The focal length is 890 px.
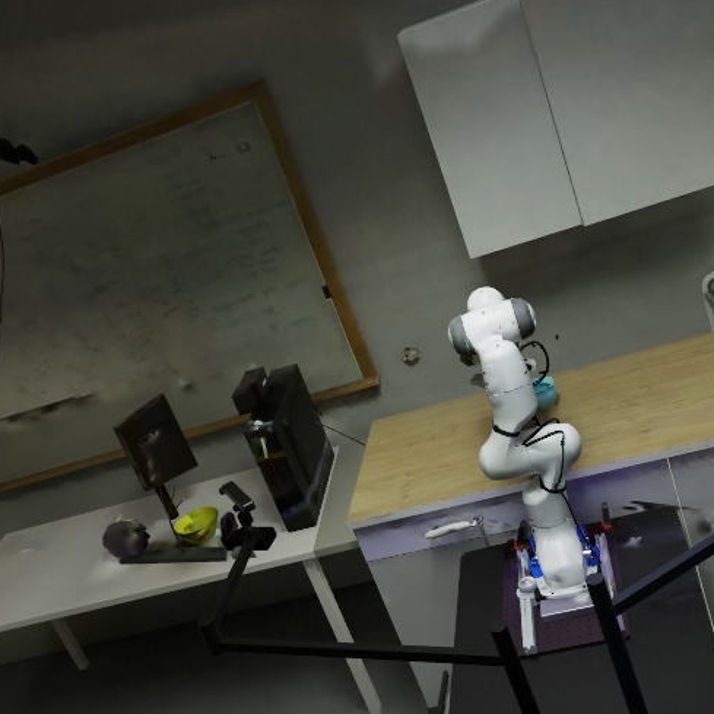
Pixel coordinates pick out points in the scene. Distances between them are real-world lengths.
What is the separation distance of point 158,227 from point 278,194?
0.485 meters

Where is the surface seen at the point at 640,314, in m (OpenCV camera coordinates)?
(1.056, -0.158, 3.326)

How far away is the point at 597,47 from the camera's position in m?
2.681

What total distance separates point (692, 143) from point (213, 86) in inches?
63.99

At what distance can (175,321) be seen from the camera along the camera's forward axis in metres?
3.532

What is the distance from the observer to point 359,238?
130.89 inches

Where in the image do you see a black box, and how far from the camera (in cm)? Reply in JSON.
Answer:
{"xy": [289, 408], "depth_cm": 309.7}

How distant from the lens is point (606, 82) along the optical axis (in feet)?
8.921

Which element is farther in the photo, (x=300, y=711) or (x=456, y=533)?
(x=300, y=711)

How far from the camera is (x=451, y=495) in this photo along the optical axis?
2589 mm

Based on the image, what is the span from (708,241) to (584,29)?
3.163ft

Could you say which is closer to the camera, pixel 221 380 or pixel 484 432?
pixel 484 432

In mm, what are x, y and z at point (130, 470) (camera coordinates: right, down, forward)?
(-976, 491, 3851)

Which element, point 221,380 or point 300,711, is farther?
point 221,380

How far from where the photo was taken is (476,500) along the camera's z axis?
2.564 meters

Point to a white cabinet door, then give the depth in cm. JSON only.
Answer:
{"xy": [475, 129], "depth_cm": 281.7}

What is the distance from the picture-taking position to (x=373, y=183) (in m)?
3.235

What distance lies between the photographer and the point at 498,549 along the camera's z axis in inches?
100.71

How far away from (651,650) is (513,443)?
557 millimetres

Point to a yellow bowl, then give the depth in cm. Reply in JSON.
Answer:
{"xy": [202, 519], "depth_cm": 330.1}
